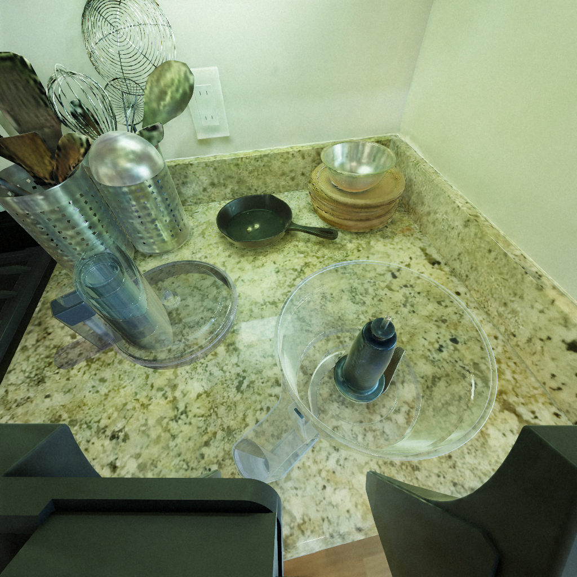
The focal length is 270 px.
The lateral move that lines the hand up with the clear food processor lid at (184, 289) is 0.18 m left.
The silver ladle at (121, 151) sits 0.37 m from the gripper's fingertips.
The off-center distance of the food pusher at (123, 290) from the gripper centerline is 0.19 m left.
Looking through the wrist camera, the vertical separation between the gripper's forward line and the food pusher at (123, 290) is 0.05 m up.
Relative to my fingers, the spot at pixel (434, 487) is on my right.
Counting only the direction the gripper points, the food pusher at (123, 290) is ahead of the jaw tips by 0.19 m.
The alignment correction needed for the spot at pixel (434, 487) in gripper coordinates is 0.16 m right and 0.16 m down.
